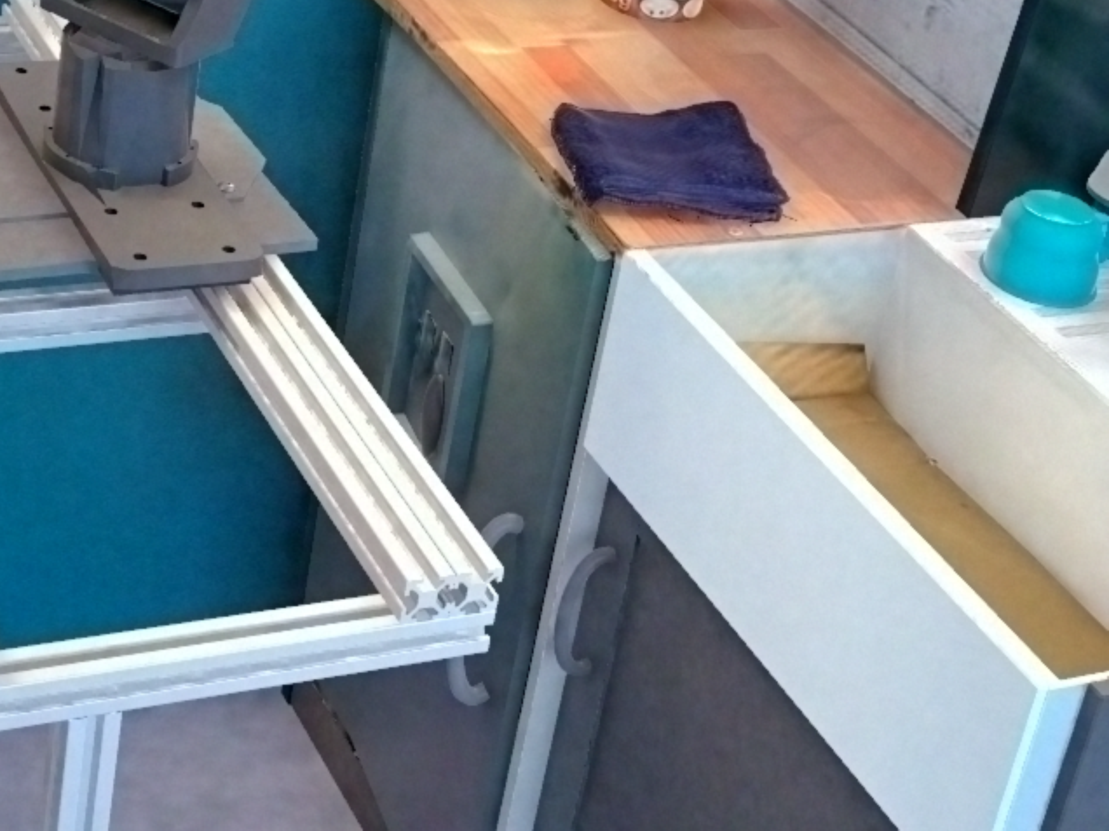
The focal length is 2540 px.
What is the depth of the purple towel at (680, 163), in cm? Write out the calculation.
Physical size ~ 10.6 cm
Opposite edges: (564, 163), (768, 163)
Size in pixels = 768 - 564 = 204 px
Distance from the camera = focal length * physical size / size in pixels = 2540 * 10.6 / 204 = 132.0 cm
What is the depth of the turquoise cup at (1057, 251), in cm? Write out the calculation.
Physical size ~ 5.1 cm
Opposite edges: (995, 231), (1098, 265)
Size in pixels = sqrt((1098 - 995)**2 + (265 - 231)**2) = 108 px
Distance from the camera = focal length * physical size / size in pixels = 2540 * 5.1 / 108 = 119.9 cm
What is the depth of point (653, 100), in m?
1.37
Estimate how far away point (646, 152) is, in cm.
128.6
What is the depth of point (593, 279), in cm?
122.9
